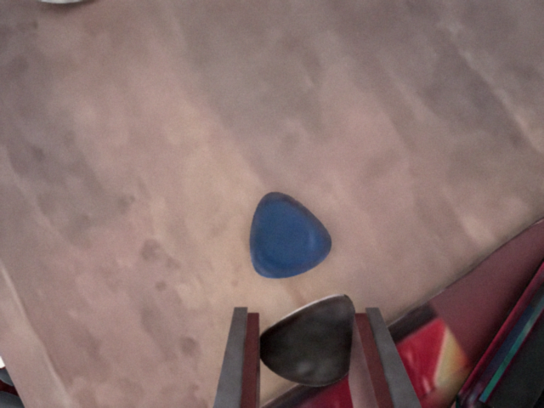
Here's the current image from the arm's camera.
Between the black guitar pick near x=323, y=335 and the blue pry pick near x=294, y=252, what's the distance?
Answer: ~52 millimeters
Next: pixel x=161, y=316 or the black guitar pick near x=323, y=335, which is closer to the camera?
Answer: the black guitar pick near x=323, y=335
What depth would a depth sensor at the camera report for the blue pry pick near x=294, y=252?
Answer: ~173 millimeters
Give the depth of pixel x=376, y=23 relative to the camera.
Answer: ~189 millimeters
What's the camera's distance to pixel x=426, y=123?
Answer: ~182 millimeters
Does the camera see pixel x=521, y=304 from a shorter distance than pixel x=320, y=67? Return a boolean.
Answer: true
